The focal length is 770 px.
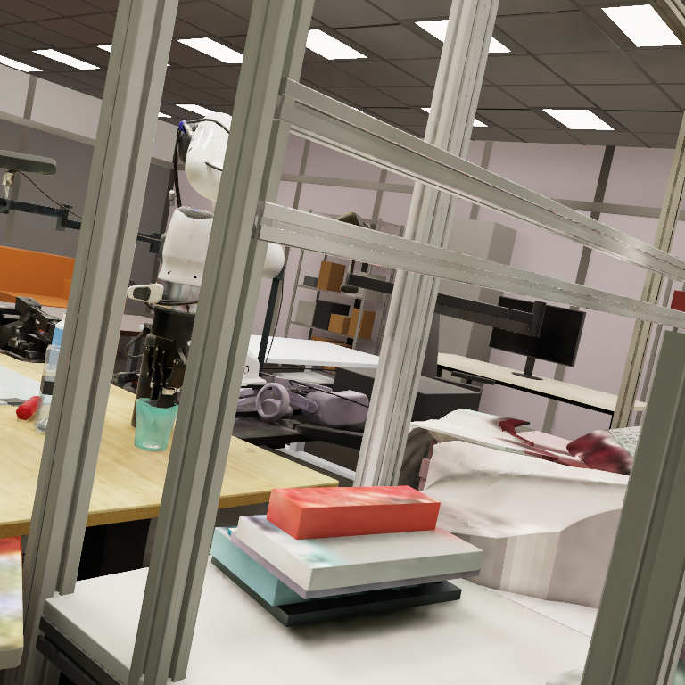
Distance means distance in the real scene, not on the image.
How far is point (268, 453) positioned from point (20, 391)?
21.48 inches

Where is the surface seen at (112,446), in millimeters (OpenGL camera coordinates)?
(-403, -182, -1348)

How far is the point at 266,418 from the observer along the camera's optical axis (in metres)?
1.899

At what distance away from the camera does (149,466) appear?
127.1cm

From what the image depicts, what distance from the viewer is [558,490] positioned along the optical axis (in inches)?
48.67

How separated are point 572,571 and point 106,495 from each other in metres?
0.700

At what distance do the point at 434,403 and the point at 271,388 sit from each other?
557 millimetres

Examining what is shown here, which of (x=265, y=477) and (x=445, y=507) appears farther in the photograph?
(x=265, y=477)

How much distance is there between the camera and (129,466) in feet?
4.098

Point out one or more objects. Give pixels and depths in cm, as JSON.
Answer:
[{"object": "white book", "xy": [383, 554], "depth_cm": 93.4}, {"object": "teal cup", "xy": [149, 437], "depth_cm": 135.6}, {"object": "purple-grey ring", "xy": [269, 412], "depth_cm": 193.4}]

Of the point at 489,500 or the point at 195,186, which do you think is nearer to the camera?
the point at 489,500

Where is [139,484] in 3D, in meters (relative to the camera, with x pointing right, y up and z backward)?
(-0.309, -0.216, -1.169)

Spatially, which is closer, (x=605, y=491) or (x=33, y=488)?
(x=33, y=488)

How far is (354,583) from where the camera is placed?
889mm

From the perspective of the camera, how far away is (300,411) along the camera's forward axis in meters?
2.009

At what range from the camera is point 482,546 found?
1.163 m

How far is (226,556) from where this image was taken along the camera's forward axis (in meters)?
1.013

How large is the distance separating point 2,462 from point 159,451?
0.292 m
